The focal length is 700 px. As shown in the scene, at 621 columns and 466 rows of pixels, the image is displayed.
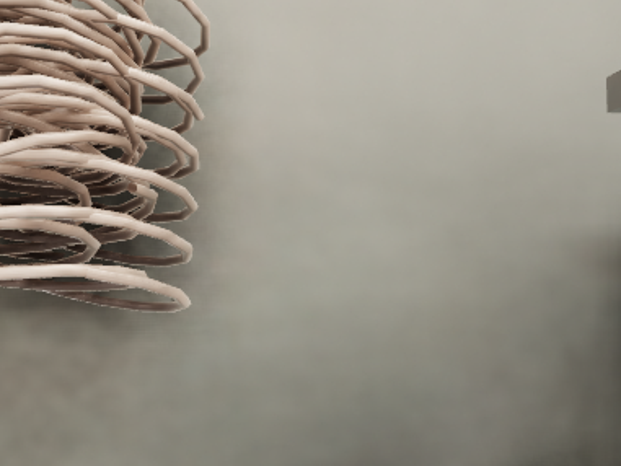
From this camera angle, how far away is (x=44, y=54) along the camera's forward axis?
3.33 inches

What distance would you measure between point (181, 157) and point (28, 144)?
0.072 ft

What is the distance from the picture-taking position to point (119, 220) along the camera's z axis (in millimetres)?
83

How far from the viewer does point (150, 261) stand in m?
0.104

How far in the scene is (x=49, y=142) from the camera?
0.080m

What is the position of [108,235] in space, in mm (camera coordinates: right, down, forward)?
(-28, 1, 100)

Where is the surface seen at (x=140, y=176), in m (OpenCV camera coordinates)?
(-0.020, -0.007, 0.086)

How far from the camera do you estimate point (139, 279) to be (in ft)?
0.269

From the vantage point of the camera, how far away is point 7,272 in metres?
0.075

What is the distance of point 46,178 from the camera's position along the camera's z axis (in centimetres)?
8.7

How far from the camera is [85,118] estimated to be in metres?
0.086

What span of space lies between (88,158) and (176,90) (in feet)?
0.054

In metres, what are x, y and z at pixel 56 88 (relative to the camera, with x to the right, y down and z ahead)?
(-0.027, -0.015, 0.079)

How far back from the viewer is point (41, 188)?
0.103m
